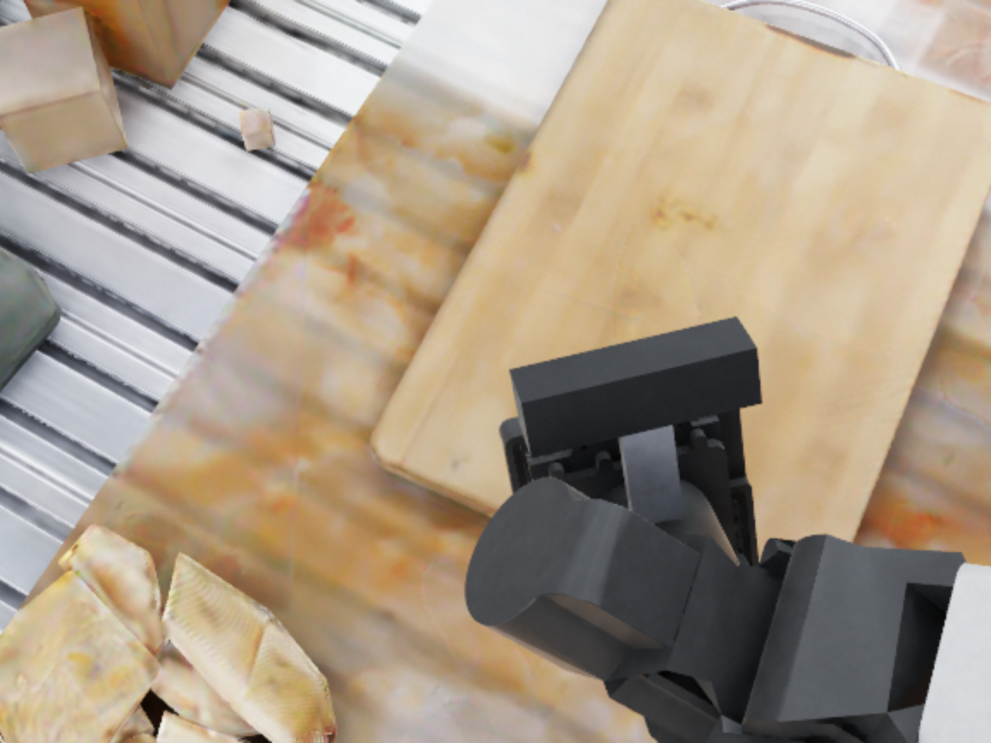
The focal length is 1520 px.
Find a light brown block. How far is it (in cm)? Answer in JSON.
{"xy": [50, 76], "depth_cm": 82.3}
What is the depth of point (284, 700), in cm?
69.7
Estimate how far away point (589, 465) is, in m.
0.622
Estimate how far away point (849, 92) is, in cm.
85.5
